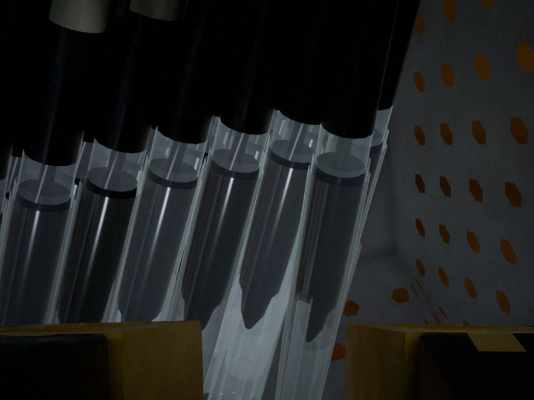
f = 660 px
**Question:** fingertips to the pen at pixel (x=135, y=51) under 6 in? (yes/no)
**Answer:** yes

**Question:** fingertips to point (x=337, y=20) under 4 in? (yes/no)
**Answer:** yes

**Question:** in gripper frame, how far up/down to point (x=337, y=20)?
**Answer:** 2.3 in up

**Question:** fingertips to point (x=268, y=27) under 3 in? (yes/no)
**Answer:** yes

